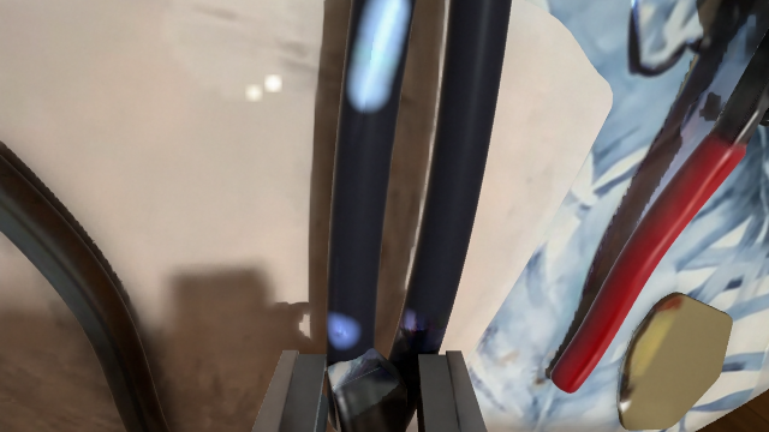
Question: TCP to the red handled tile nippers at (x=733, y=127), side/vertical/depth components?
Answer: right by 118 mm, up by 59 mm, forward by 54 mm

